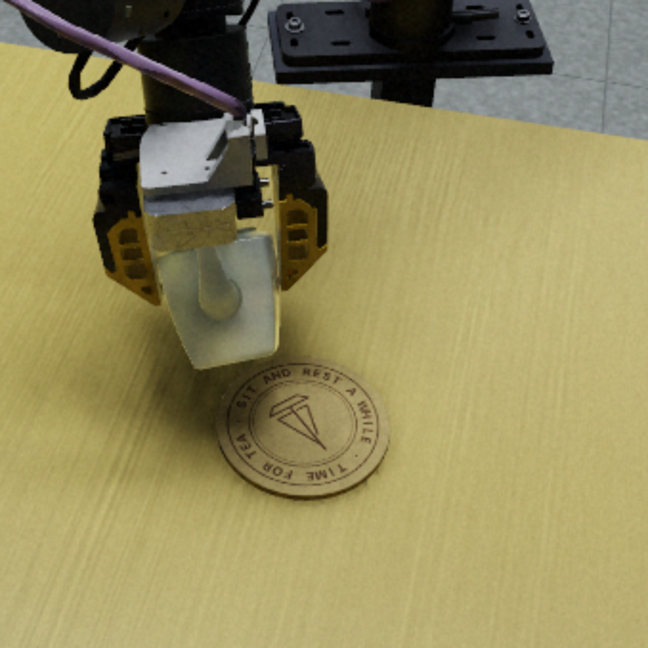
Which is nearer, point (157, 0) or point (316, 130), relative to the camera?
point (157, 0)

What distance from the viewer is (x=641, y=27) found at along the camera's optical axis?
226.9 cm

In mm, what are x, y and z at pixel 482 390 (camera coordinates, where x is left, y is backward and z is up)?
(-91, -740, -38)

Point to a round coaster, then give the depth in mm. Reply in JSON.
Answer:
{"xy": [327, 427], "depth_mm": 712}

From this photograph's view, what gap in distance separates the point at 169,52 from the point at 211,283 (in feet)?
0.386

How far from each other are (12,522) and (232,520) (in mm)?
115

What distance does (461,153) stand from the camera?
0.879 metres

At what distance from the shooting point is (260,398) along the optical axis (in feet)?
2.374

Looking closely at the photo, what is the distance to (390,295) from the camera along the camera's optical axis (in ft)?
2.583

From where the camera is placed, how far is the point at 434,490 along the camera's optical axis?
69.4cm

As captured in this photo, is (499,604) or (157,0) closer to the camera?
(157,0)

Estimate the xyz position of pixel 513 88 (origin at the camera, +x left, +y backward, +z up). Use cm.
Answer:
(-31.9, -213.2, 39.6)

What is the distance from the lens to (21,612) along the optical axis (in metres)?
0.636

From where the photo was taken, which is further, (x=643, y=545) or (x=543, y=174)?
(x=543, y=174)

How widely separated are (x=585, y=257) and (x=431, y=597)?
0.268m

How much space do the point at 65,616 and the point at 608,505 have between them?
11.33 inches

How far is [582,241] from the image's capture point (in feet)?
2.707

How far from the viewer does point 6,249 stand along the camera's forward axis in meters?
0.801

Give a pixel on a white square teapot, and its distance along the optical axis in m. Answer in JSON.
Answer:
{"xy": [239, 302], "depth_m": 0.660}
